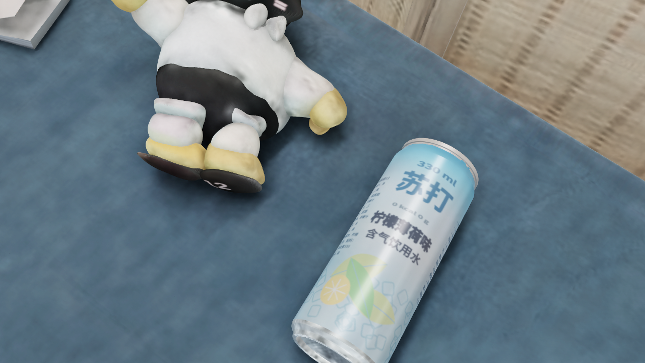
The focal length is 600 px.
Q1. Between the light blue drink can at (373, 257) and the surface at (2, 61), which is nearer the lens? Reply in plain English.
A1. That's the light blue drink can at (373, 257).

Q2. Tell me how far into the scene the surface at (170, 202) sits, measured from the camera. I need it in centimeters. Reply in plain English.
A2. That's 39 cm.

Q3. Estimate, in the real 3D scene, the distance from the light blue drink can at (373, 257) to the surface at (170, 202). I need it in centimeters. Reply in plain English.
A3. It comes to 15 cm.

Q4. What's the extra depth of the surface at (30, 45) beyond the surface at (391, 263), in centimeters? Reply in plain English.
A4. Approximately 10 cm.

